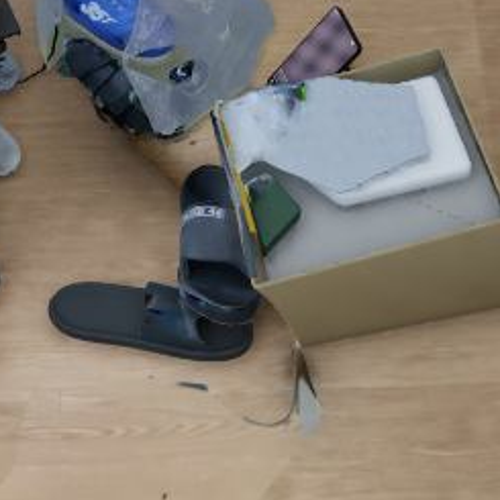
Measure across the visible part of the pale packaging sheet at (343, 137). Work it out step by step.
Actual size ≈ 28.1 cm
Edge pixels: (233, 166), (448, 110)
Size in the image = √((448 − 233)² + (166 − 110)²) = 222 px
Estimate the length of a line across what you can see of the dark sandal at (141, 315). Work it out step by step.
Actual size ≈ 27.3 cm
Edge pixels: (51, 299), (254, 336)
Size in the image = √((254 − 51)² + (336 − 299)²) = 206 px
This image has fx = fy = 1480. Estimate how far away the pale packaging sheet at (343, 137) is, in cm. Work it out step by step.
Depth = focal length × actual size ÷ size in the image = 1480 × 28.1 ÷ 222 = 187.3 cm
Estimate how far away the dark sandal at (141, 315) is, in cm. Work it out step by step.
Depth = focal length × actual size ÷ size in the image = 1480 × 27.3 ÷ 206 = 196.1 cm
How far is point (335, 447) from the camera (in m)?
1.84
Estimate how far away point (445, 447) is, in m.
1.84
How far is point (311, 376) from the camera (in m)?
1.89
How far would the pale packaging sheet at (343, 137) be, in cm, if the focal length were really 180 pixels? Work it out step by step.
Depth = focal length × actual size ÷ size in the image = 180 × 28.1 ÷ 222 = 22.8 cm
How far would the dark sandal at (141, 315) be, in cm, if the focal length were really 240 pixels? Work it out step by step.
Depth = focal length × actual size ÷ size in the image = 240 × 27.3 ÷ 206 = 31.8 cm
